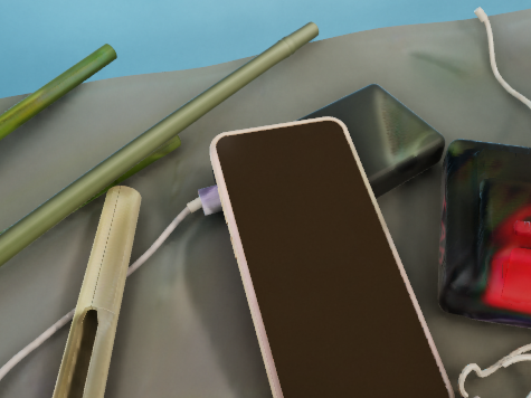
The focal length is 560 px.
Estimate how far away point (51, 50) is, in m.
0.90
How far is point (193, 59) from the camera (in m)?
0.98
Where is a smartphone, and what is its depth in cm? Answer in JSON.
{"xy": [380, 379], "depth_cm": 25.3}
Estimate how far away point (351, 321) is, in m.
0.27
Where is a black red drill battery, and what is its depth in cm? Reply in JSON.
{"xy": [513, 257], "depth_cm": 26.0}
